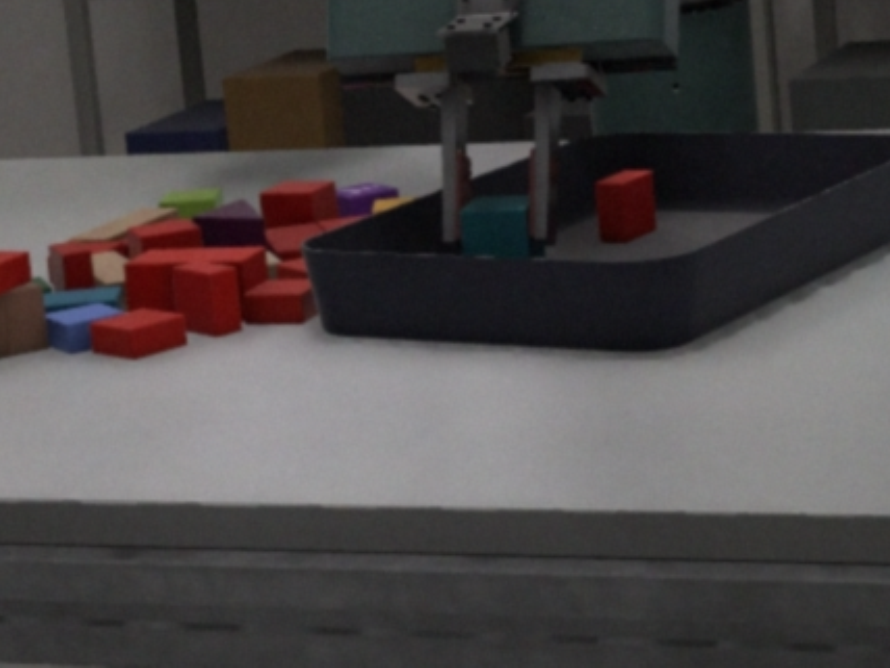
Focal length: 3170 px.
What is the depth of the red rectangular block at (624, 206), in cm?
151.6
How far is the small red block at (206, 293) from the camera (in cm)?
141.4
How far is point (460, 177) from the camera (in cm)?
138.2
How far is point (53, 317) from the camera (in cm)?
138.8
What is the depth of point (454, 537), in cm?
107.9
